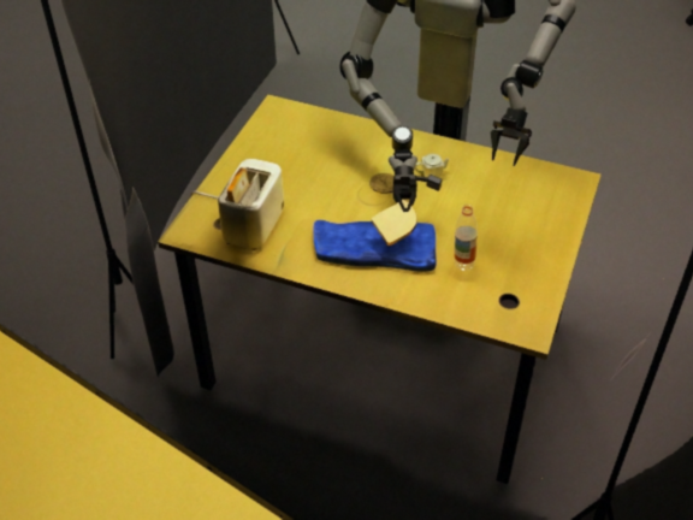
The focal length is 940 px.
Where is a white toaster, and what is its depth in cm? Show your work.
Pixel: (267, 208)
Opposite edges: (241, 246), (260, 160)
Span in the image = √((260 − 241)² + (246 − 160)²) = 88 px
Real span ≈ 26.4 cm
Depth = focal length × real span ÷ span in the image = 940 × 26.4 ÷ 88 = 282.0 cm
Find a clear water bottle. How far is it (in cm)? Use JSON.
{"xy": [462, 231], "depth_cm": 259.3}
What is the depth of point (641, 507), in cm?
299.9
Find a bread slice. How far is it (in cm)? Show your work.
Pixel: (397, 229)
Opposite edges: (379, 232), (415, 211)
Span in the image = √((415 − 379)² + (232 − 211)²) = 42 px
Real span ≈ 12.2 cm
Depth = focal length × real span ÷ span in the image = 940 × 12.2 ÷ 42 = 273.0 cm
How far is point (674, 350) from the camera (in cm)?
345.7
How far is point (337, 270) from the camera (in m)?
2.688
